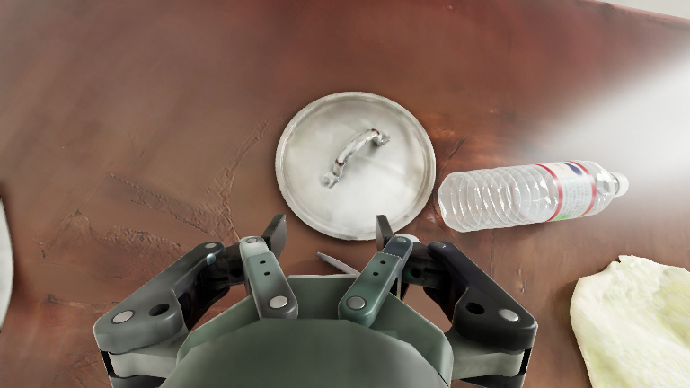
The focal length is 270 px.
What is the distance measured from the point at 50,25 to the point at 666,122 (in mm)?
855

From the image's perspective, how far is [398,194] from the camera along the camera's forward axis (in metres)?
0.314

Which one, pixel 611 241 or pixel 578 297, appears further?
pixel 611 241

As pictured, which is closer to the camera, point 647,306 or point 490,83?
point 647,306

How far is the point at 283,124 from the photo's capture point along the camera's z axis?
0.344 meters

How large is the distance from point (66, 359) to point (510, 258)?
1.540 ft

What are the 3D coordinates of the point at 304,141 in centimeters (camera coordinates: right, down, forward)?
(-5.0, -6.4, 33.0)

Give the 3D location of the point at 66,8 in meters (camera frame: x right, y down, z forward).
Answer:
(-0.397, -0.264, 0.384)

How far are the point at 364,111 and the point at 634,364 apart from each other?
1.228ft

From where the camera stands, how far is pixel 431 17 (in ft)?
1.328

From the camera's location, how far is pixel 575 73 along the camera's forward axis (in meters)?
0.385

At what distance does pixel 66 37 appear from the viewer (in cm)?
37.0

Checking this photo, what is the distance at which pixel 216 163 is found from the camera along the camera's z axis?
326mm

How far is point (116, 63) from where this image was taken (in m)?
0.361

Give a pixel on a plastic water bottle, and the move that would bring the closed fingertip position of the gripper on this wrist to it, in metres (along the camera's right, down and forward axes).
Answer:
(482, 189), offset (0.141, -0.026, 0.070)

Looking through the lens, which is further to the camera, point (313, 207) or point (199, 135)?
point (199, 135)

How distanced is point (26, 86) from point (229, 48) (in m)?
0.258

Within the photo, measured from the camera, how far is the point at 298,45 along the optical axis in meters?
0.381

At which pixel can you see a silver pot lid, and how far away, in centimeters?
[320, 167], 31.8 centimeters
